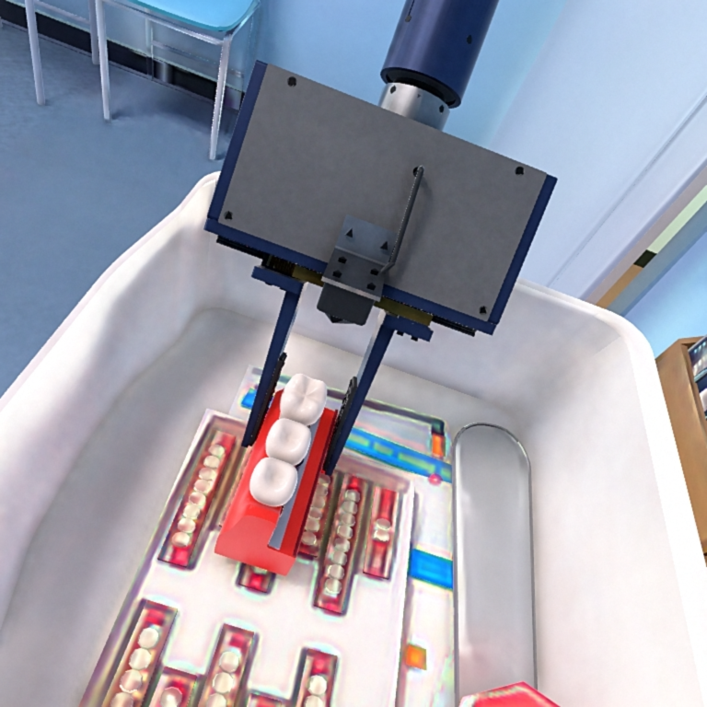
(1) Tell me which of the gray case @ (500, 544) and the blue chair @ (241, 11) is more distant from the lens. Reply in plain English.
Solution: The blue chair, it's more distant.
(2) What's the depth of the surface at (201, 227) in this frame? Reply in plain English.
Solution: 331 mm or so.
(3) If you measured from the camera, how much farther would the surface at (530, 112) be than the surface at (439, 566)? Reply in plain English.
Solution: The surface at (530, 112) is farther by 1181 mm.
(4) Please tell me the depth of the surface at (78, 494) as seen from the camera. Reply in plain English.
Solution: Depth: 286 mm.
(5) Determine the distance from the surface at (512, 429) to the surface at (439, 566). Reply in plain English.
Solution: Approximately 127 mm.
(6) At what distance from the camera does the surface at (650, 674) appear? Reply in plain English.
Solution: The surface at (650, 674) sits about 232 mm away.
